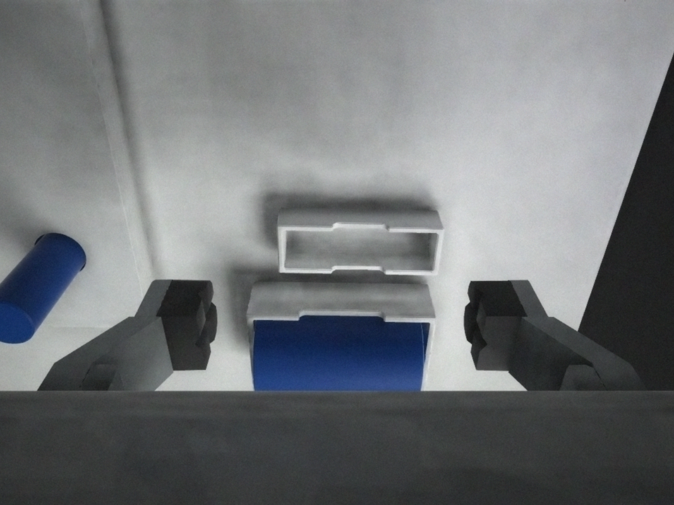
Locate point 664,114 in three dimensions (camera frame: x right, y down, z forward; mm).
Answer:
(106, -45, 173)

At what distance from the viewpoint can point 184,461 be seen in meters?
0.081

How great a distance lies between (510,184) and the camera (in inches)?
7.06

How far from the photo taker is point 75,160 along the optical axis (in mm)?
160

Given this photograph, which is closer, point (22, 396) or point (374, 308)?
point (22, 396)

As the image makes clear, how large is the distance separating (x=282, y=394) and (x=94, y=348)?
0.047m

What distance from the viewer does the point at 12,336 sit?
0.150m

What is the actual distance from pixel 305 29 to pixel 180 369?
0.329 ft

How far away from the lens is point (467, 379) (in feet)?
0.749

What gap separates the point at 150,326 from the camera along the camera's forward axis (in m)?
0.122

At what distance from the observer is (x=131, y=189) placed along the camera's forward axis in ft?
0.574

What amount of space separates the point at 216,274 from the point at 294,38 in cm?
8.9

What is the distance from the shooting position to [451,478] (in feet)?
0.259

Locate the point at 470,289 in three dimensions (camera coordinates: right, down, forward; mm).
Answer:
(35, 10, 139)

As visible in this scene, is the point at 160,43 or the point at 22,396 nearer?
the point at 22,396

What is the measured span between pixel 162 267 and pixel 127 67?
7.2cm
